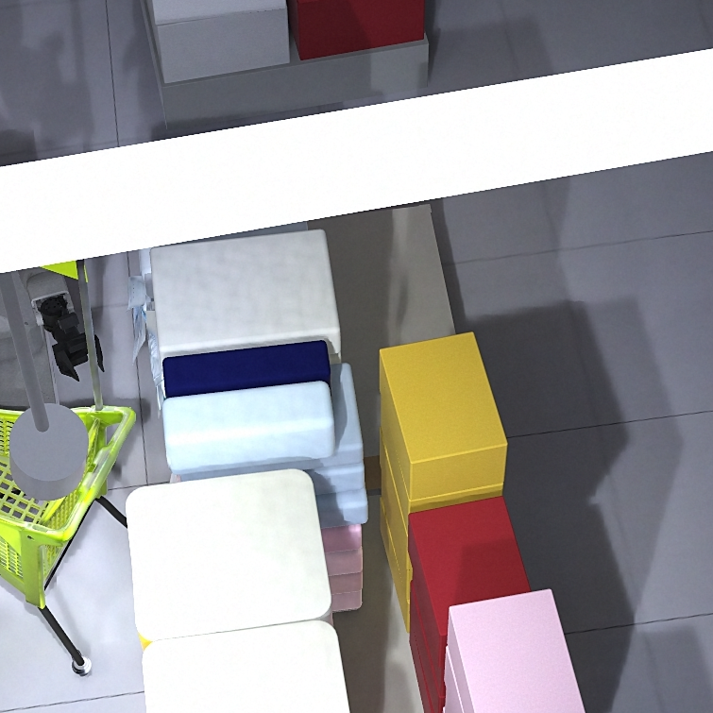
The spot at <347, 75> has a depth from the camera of 618 centimeters.
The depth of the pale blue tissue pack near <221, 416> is 438 centimeters.
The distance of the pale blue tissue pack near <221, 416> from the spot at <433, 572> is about 56 centimeters.
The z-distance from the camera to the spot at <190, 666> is 414 centimeters.
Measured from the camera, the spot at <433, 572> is 444 centimeters away.
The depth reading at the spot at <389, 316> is 560 centimeters.
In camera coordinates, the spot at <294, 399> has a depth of 440 centimeters.
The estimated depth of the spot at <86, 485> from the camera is 464 centimeters.
